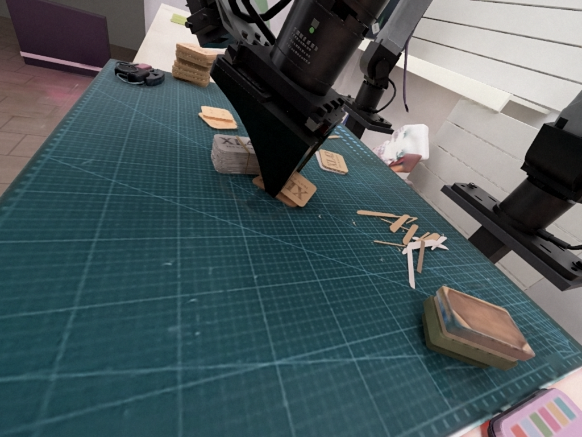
From the viewpoint, the keychain at (x=137, y=74) is farther than the rectangular block at (x=458, y=318) by approximately 22cm.
Subtracting the depth of the surface at (x=128, y=407) from that of the surface at (x=132, y=260) gives 5cm.
For the surface at (x=161, y=268) versus the surface at (x=126, y=127), the deeper object is the surface at (x=126, y=127).
The camera sees the surface at (x=289, y=264) at a depth of 20cm.
Subtracting the depth of the surface at (x=573, y=411) from that of the surface at (x=574, y=211) gives 72cm.
